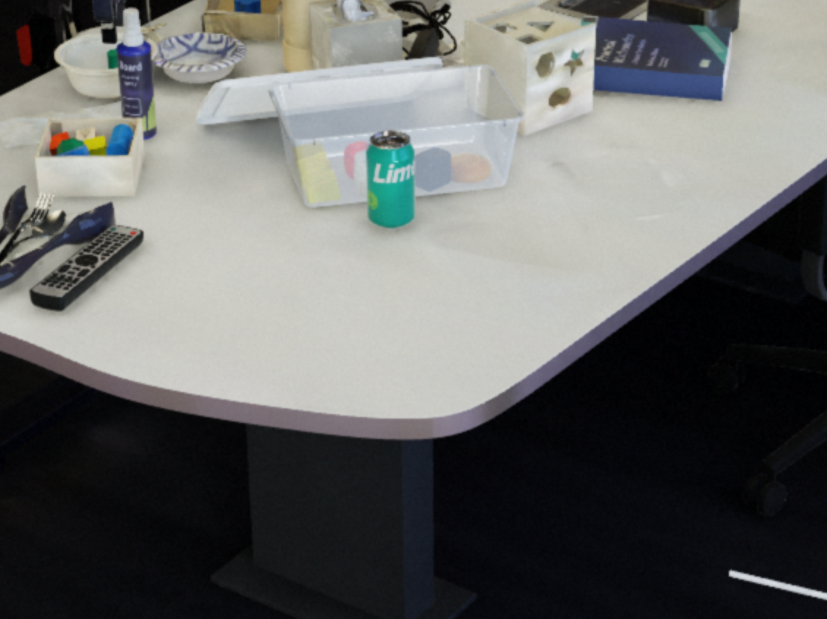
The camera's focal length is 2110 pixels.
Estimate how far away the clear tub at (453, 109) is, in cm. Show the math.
Real span ≈ 32.7 cm
Edges: (284, 146), (523, 121)
Span in pixels = √((523 - 284)² + (146 - 121)²) = 240 px
Distance = focal length × real span / span in pixels = 2110 × 32.7 / 240 = 287.5 cm
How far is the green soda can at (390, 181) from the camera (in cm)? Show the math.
Real span ≈ 13.2 cm
Edges: (390, 130), (390, 229)
Span in pixels = 229 - 130 = 99 px
Distance = focal length × real span / span in pixels = 2110 × 13.2 / 99 = 281.3 cm
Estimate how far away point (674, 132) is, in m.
3.11
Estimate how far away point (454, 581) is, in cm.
337.9
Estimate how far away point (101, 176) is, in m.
2.88
